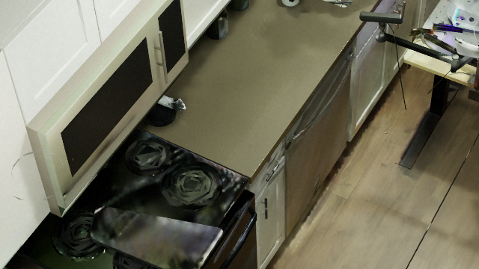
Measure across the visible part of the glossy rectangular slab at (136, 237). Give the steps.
Actual span ≈ 45.2 cm
Edge pixels: (90, 229), (211, 252)
Apparent span = √((211 − 90)² + (252 − 229)²) = 123 px
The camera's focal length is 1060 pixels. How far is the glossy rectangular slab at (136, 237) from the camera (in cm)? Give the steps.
Distance = focal length × actual span / apparent span = 1060 × 45.2 / 123 = 389.5 cm
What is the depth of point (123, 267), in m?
3.80
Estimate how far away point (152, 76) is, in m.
3.54
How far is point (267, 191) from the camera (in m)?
4.32
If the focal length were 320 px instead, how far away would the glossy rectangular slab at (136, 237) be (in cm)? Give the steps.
Distance = focal length × actual span / apparent span = 320 × 45.2 / 123 = 117.6 cm
